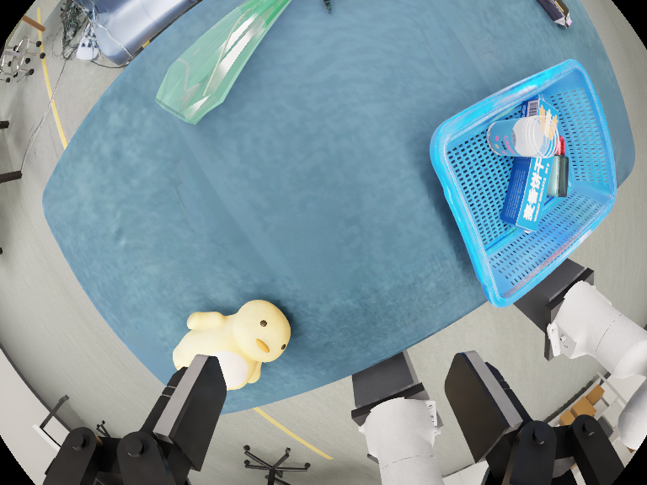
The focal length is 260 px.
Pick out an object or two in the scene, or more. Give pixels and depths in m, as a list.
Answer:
- duck plush (232, 347): 0.339 m
- plastic jar (536, 135): 0.232 m
- blue basket (468, 125): 0.227 m

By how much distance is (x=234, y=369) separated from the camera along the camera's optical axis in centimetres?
33.4

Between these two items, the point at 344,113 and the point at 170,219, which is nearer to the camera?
the point at 344,113

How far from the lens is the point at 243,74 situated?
299mm

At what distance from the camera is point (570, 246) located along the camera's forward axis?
10.54 inches

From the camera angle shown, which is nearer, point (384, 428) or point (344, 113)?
point (344, 113)

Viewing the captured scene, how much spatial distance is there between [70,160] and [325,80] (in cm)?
51.2

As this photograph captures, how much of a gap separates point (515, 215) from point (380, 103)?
0.260 m

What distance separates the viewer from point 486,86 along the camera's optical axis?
0.971 ft

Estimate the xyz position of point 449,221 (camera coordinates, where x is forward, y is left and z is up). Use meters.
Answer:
(0.364, -0.192, 0.031)

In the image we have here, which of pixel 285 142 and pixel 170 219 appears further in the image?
pixel 170 219

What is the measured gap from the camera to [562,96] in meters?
0.250

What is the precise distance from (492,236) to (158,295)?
59.5 cm

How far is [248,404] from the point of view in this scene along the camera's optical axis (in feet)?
1.615

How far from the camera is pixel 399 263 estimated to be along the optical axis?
1.261 ft

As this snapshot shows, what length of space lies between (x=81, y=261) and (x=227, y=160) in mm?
424

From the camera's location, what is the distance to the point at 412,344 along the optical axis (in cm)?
43.4

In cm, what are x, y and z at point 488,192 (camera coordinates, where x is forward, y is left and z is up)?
(34.3, -25.7, 7.8)
